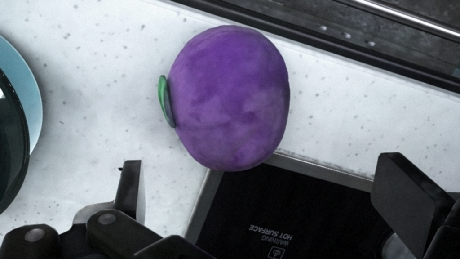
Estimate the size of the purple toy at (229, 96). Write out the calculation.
Actual span ≈ 7.7 cm
Edges: (190, 39), (270, 155)
Span in the image = √((270 - 190)² + (155 - 39)²) = 141 px
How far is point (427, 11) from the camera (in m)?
1.09
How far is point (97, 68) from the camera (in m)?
0.27
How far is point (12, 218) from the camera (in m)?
0.32
